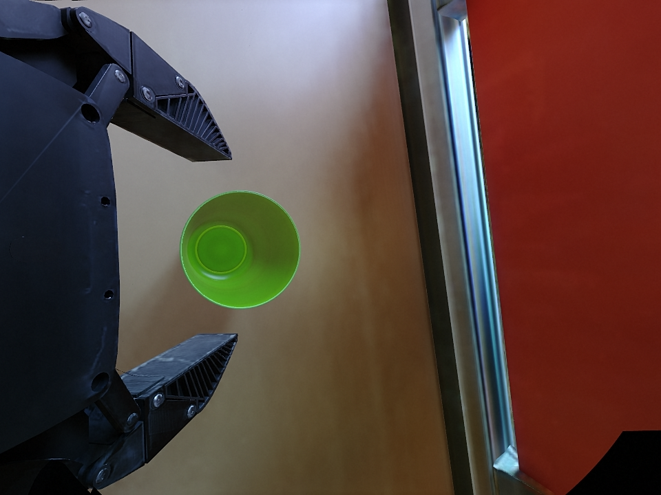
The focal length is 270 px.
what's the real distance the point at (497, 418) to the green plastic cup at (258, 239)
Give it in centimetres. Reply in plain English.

The vector from the point at (497, 418) to the green plastic cup at (258, 239) has a length of 44.9 cm.

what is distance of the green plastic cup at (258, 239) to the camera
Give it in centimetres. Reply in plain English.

The distance between the lens and the green plastic cup at (258, 239) is 24.9 cm.

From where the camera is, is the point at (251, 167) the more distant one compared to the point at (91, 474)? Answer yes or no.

yes

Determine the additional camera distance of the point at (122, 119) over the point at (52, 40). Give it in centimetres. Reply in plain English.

The front-to-back separation from the point at (52, 40) back to the point at (122, 119) is 2.9 cm.

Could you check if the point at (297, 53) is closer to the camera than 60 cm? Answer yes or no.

yes

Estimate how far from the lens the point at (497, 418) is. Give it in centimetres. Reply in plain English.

As far as I can tell, the point at (497, 418) is 41.0 cm from the camera.

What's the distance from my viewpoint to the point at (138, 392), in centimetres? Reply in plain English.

The point at (138, 392) sits 9.9 cm from the camera.

